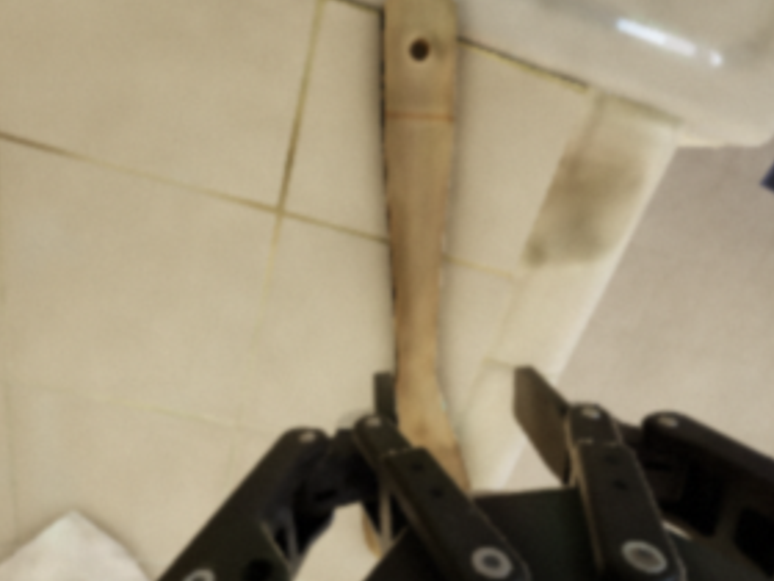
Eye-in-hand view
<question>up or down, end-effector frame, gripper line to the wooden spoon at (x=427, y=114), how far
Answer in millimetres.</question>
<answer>Up: 103 millimeters.</answer>
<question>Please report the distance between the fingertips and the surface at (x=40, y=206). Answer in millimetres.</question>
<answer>184 millimeters.</answer>
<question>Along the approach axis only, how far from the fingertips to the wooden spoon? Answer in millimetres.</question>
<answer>23 millimeters.</answer>
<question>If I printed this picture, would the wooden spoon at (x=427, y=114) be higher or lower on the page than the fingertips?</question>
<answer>Higher.</answer>
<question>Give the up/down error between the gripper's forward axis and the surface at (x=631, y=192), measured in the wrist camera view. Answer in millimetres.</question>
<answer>Up: 75 millimeters.</answer>
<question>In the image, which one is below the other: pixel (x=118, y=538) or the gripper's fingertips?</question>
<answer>Pixel (x=118, y=538).</answer>
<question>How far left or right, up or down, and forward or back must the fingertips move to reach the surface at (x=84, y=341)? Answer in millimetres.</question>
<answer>Left: 165 millimeters, up: 9 millimeters and forward: 39 millimeters.</answer>
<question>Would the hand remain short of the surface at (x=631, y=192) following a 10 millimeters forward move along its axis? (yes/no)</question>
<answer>Yes.</answer>
